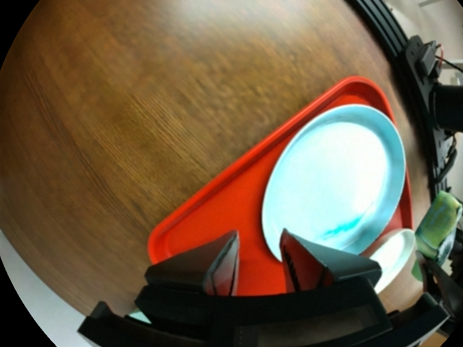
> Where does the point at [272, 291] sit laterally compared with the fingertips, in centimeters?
2.6 centimeters to the right.
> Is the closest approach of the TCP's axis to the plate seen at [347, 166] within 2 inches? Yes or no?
No.
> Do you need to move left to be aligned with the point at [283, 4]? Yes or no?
No.
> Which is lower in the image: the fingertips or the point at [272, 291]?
The point at [272, 291].
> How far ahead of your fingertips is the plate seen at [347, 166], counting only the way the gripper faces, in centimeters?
5.9 centimeters.
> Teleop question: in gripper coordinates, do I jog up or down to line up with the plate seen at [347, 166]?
Up.
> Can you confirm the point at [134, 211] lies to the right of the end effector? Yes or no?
No.
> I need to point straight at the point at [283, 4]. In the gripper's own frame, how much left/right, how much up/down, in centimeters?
2.5 centimeters to the right, 19.6 centimeters up.
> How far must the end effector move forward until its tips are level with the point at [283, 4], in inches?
1.9 inches.
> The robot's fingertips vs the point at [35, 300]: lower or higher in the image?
Higher.
